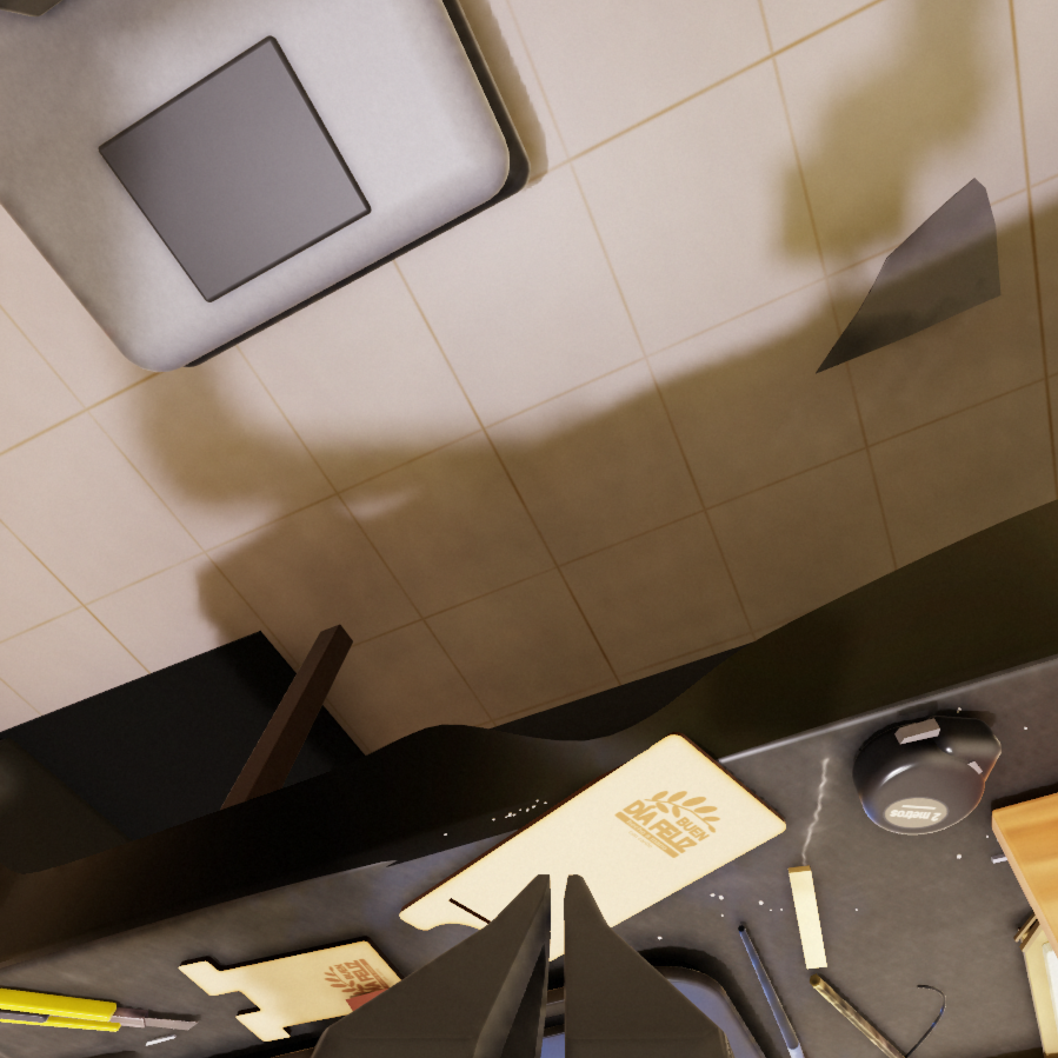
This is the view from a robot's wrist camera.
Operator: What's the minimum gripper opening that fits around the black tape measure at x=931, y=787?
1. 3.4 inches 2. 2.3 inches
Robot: 2.
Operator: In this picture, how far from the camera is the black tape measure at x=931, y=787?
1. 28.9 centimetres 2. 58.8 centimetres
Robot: 1.
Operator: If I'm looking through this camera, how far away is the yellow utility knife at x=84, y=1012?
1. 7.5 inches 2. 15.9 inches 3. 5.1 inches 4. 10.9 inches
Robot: 2.
